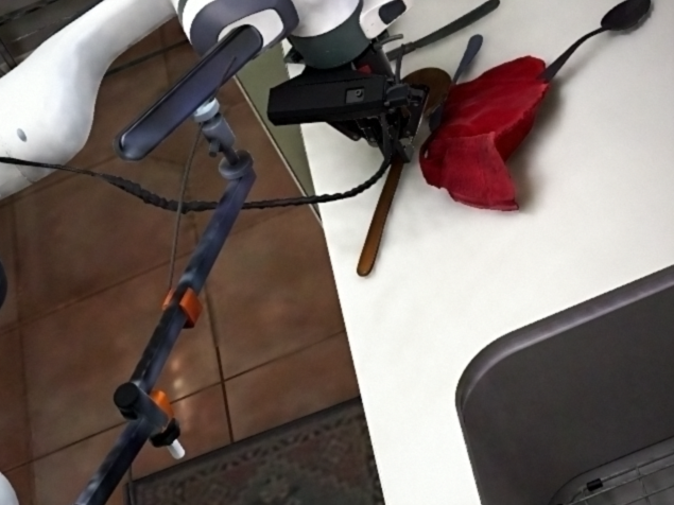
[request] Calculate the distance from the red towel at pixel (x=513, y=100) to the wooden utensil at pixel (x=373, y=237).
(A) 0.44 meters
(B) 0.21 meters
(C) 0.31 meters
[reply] B
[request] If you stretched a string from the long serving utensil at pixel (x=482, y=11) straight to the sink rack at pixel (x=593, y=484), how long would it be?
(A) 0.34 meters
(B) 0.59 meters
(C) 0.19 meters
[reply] B
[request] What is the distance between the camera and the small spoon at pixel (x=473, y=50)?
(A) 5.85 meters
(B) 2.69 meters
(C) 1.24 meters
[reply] B
